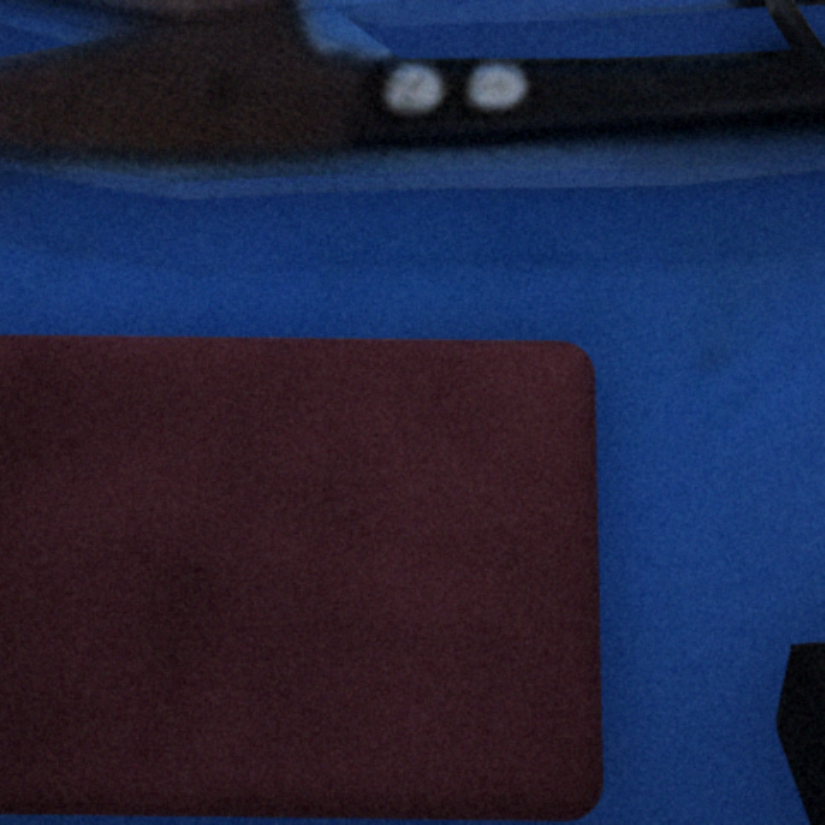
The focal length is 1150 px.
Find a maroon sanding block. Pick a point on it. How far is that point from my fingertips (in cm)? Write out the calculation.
Where the fingertips would meet: pixel (270, 556), depth ≈ 9.5 cm
Maroon sanding block: pixel (234, 588), depth ≈ 8.9 cm
Ahead = object depth − fingertip depth = 8.9 − 9.5 = -0.6 cm
Right of the fingertips ≈ -0.2 cm
Down from the fingertips ≈ 0.2 cm
Total distance = √(ahead² + right² + down²) = √((-0.6)² + (-0.2)² + 0.2²) = 0.7 cm
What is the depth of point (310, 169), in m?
0.102
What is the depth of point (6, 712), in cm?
8.7
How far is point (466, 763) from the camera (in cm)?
8.7
